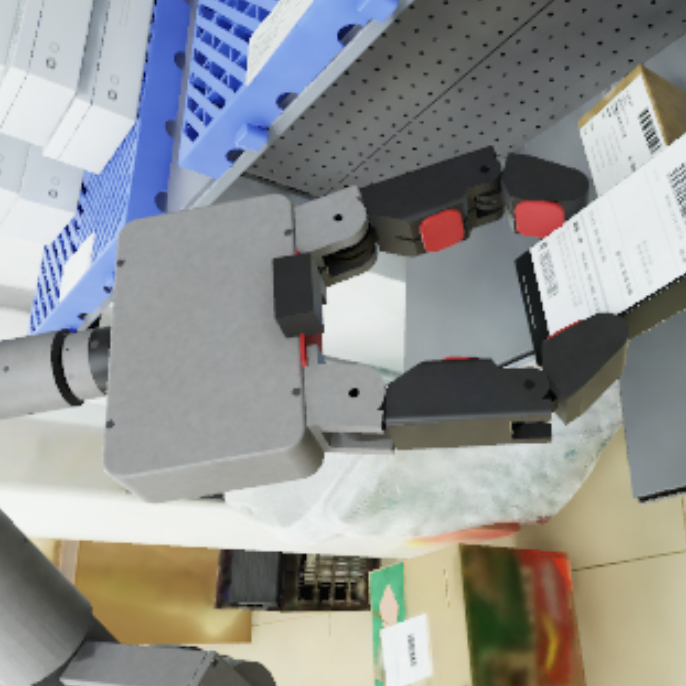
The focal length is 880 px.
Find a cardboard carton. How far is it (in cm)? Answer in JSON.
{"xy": [477, 618], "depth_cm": 153.3}
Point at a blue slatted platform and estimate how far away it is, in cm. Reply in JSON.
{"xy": [285, 25], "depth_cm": 51.3}
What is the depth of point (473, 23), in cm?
92.7
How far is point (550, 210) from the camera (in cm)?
53.4
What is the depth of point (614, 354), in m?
0.474
